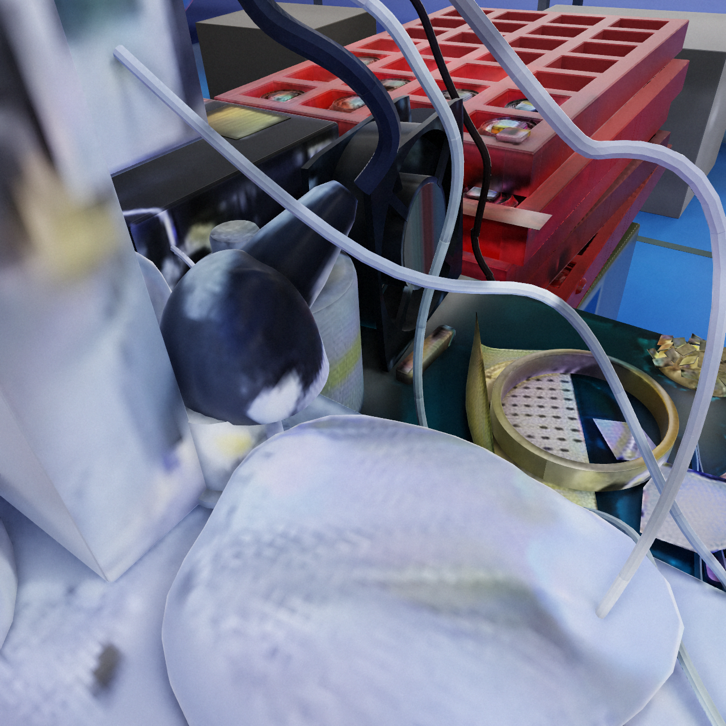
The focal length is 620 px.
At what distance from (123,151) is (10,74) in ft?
0.087

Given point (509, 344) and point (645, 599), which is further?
point (509, 344)

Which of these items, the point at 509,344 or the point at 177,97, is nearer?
the point at 177,97

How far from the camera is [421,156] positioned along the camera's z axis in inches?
14.11

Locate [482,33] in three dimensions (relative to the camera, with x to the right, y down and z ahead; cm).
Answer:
(1.5, -4.2, 7.9)

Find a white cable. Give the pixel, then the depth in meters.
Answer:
(307, 215), 0.122 meters

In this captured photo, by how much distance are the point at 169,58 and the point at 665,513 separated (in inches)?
5.42

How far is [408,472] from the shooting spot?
6.06 inches

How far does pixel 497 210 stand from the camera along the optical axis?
0.470 m

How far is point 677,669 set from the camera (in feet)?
0.482

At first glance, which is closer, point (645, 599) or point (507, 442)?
point (645, 599)

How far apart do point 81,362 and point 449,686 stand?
10.3 cm

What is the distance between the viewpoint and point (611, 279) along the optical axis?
0.724 m

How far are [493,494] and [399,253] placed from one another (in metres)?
0.204

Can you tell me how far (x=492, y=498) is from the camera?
148 millimetres

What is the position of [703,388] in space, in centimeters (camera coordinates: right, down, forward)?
(5.6, 0.4, 10.2)

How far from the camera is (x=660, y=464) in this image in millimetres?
281

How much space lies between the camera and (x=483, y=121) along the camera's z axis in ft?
1.801
